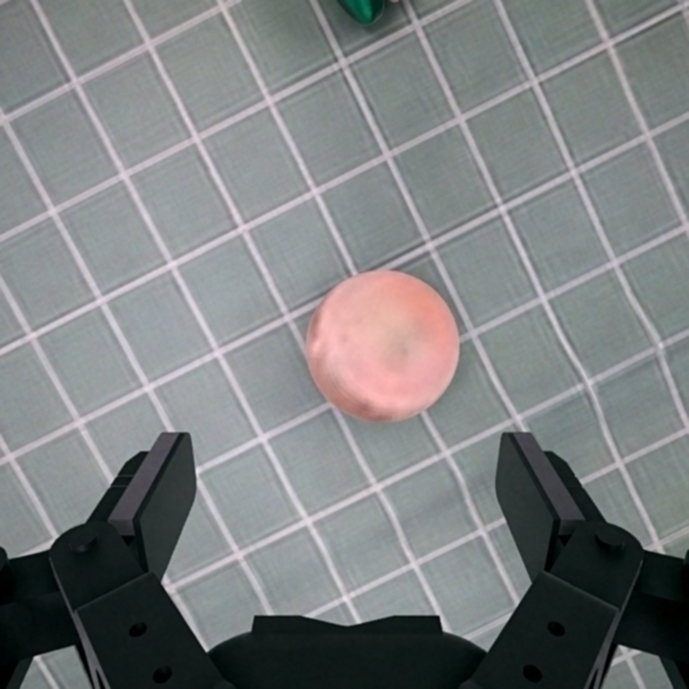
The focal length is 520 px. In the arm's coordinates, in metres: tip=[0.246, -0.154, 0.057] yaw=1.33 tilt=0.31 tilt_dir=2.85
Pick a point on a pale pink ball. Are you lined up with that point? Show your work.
Pale pink ball: at (357, 342)
Spot straight below the gripper: (343, 407)
Offset right in the picture ≈ 0.006 m
Offset up in the picture ≈ 0.027 m
Picture right, in the arm's axes = (cos(yaw), sin(yaw)) = (cos(1.33), sin(1.33)) = (0.238, 0.971)
Picture up, in the arm's axes = (-sin(yaw), cos(yaw)) = (-0.971, 0.238)
Move = offset right * picture right + offset up * picture up = 0.006 * (0.238, 0.971) + 0.027 * (-0.971, 0.238) = (-0.025, 0.012) m
Target = tip + move = (0.246, -0.154) + (-0.025, 0.012) = (0.221, -0.142) m
Distance to move = sqrt((-0.025)^2 + 0.012^2) = 0.028 m
Lined up (within 0.02 m)? 0.028 >= 0.02, so no
